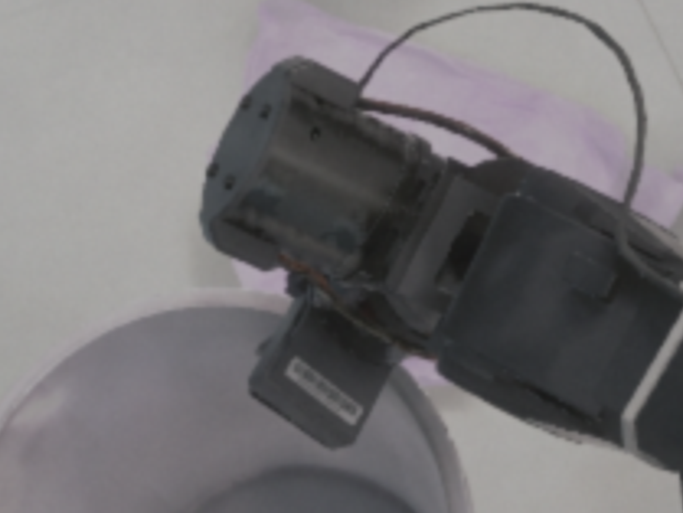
Camera distance of point (x=161, y=243)?
1: 1.60 m
2: 0.76 m
1
Camera distance of point (x=593, y=472)?
1: 1.43 m
2: 2.07 m
3: 3.01 m
4: 4.38 m
1
Camera distance of point (x=475, y=436)?
1: 8.79 m
2: 1.46 m
3: 4.83 m
4: 2.65 m
2
